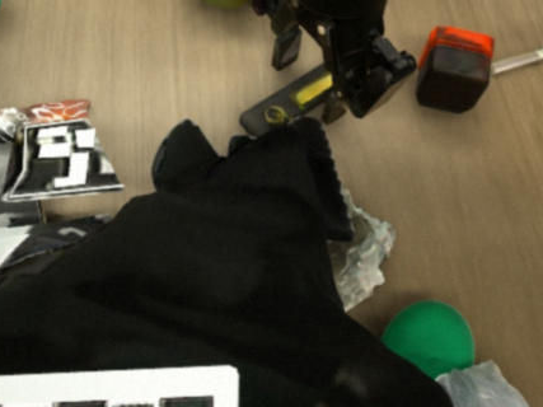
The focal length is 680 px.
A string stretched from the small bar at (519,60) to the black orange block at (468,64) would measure 97 millimetres.
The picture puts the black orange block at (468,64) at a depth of 493 millimetres.
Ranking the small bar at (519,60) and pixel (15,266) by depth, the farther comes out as the small bar at (519,60).
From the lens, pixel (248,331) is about 278 millimetres away.
